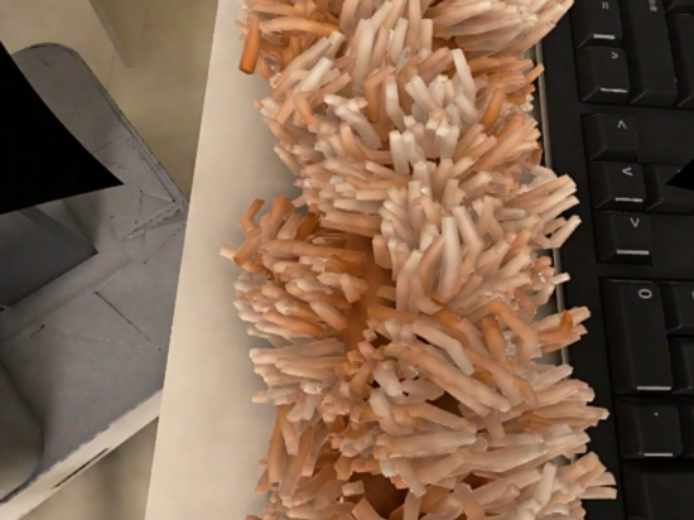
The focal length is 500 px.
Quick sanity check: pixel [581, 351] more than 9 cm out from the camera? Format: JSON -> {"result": true}
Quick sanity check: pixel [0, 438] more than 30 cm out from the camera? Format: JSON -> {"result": true}
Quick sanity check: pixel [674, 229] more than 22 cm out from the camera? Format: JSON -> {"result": false}
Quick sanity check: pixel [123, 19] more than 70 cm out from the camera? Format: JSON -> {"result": true}
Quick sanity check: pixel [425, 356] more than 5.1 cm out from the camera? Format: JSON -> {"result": true}
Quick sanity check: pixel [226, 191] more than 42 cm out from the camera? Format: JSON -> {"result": false}
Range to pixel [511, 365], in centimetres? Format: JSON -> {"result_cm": 10.7}
